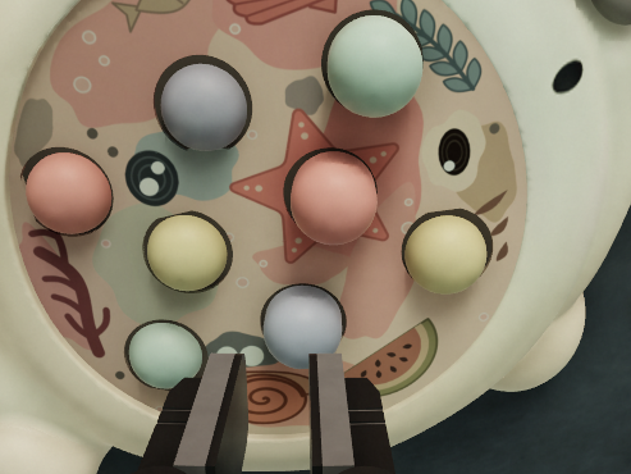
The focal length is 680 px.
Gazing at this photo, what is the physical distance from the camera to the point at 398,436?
0.697ft

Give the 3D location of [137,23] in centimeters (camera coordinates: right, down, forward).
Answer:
(-4.3, -5.2, 16.6)

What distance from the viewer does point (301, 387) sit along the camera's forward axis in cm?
20.4

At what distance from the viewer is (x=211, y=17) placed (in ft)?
0.542

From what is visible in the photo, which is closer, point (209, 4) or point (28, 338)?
point (209, 4)

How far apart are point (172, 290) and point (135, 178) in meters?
0.034

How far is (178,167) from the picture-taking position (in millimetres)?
179

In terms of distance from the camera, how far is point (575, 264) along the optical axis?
0.640 ft

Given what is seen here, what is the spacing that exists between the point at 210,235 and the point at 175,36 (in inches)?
2.02

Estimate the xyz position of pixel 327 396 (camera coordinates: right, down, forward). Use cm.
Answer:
(0.2, 2.9, 12.2)

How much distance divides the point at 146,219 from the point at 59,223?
0.022m

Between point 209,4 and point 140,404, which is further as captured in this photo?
point 140,404

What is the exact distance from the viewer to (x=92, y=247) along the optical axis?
0.188m

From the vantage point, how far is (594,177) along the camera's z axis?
0.185 meters

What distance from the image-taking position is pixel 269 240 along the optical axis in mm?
186

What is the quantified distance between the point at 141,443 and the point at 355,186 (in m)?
0.111

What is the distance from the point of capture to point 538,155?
17.6cm

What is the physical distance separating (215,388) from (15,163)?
9.5cm

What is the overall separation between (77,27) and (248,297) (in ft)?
0.271

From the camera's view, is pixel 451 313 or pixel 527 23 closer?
pixel 527 23

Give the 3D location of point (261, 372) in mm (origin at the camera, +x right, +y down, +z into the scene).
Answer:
(-16, 41, 202)
